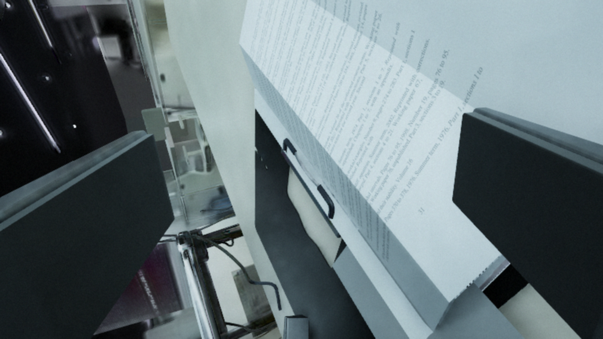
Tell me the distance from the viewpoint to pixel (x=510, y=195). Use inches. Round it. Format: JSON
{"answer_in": 3}

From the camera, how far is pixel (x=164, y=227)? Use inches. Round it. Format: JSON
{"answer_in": 4}

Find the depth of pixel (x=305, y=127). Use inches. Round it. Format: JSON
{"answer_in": 9}

